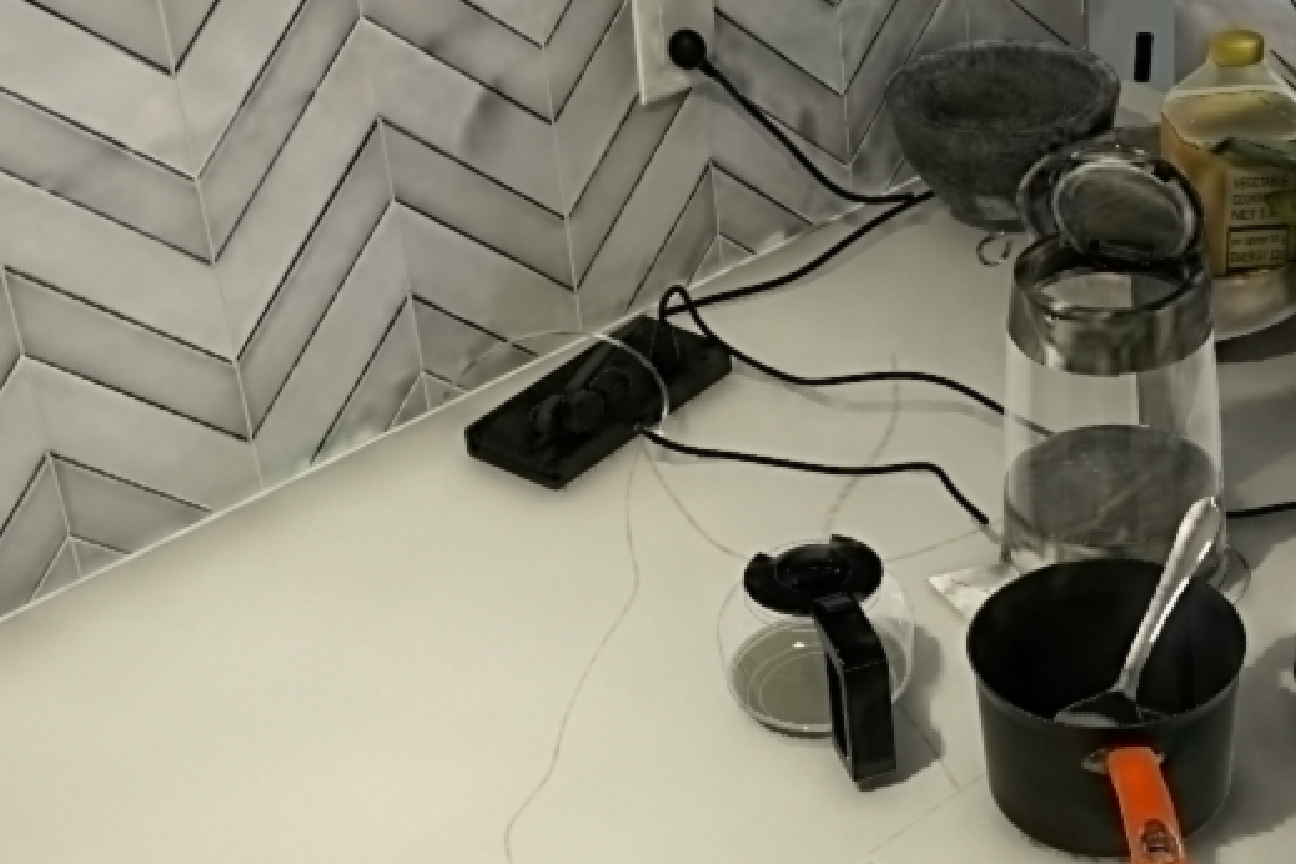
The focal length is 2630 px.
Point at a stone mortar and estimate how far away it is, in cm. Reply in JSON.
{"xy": [970, 96], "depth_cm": 233.0}
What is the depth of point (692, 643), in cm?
179.0
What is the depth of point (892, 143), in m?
2.340
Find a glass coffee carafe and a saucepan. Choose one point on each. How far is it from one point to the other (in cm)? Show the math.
Glass coffee carafe: at (837, 675), depth ≈ 164.0 cm
Saucepan: at (1099, 780), depth ≈ 153.9 cm
Difference across the image ≈ 16.4 cm
Depth difference = 164.0 - 153.9 = 10.1 cm
Total distance = √(difference across the image² + depth difference²) = √(16.4² + 10.1²) = 19.3 cm
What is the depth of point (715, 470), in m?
1.975
